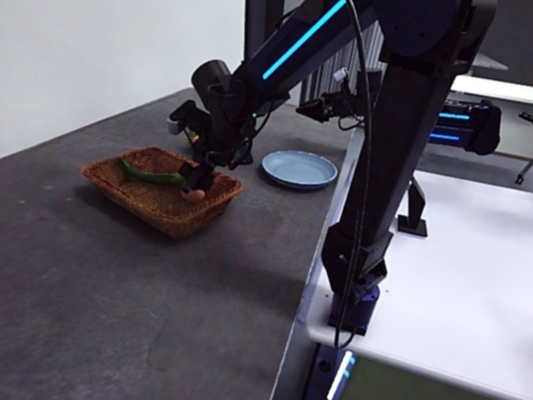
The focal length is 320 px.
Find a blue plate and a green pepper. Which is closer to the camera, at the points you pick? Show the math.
Blue plate: pixel (305, 167), depth ≈ 90.4 cm
Green pepper: pixel (166, 178), depth ≈ 70.2 cm
Depths: 70.2 < 90.4
Closer: green pepper
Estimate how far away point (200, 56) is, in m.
1.492
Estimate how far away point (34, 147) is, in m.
0.836
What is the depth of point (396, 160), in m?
0.312
